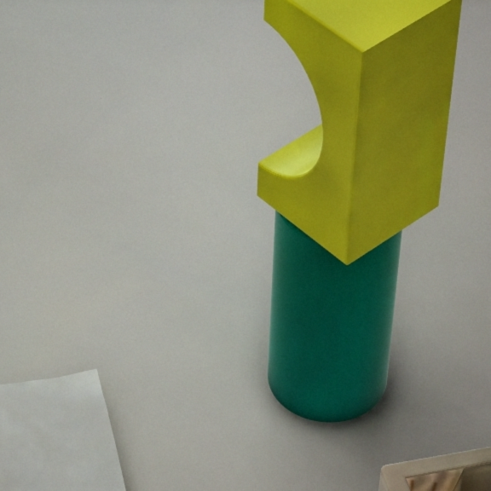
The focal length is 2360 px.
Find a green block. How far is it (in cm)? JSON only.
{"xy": [330, 370], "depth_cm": 54.3}
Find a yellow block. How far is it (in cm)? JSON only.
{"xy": [385, 128], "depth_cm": 48.9}
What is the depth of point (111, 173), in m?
0.617
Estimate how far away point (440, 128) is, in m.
0.504
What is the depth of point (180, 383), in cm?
56.6
